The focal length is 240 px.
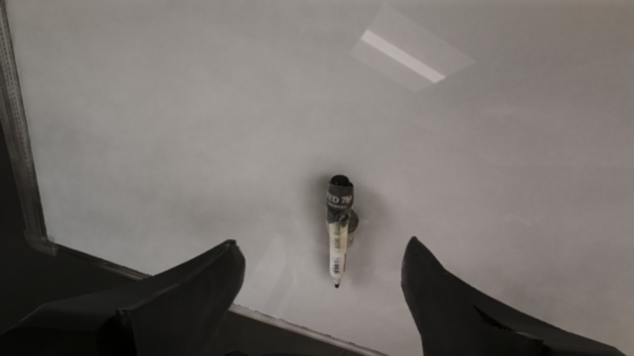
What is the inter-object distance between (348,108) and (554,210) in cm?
19.6

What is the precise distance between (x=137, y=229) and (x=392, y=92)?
0.28 m

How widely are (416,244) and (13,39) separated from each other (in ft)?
0.94

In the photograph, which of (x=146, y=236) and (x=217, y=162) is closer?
(x=217, y=162)

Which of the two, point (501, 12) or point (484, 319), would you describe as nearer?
point (484, 319)

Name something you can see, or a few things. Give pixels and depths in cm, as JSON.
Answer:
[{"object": "whiteboard marker", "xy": [336, 207], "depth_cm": 17.8}]

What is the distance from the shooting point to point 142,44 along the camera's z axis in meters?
0.16

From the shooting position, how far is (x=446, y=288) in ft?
0.26

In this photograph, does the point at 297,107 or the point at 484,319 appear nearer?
the point at 484,319

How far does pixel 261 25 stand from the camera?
0.484 ft

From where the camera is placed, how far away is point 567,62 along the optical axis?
14.6cm

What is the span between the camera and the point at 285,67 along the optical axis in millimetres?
159

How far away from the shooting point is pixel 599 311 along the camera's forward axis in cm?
26.1

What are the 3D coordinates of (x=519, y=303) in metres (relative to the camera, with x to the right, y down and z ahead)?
(0.226, 0.140, 0.264)

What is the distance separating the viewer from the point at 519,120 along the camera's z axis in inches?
6.49

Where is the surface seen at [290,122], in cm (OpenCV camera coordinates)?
(-2.0, -4.2, 17.8)

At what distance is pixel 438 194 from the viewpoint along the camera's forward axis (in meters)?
0.20

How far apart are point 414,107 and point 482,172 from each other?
8.0cm
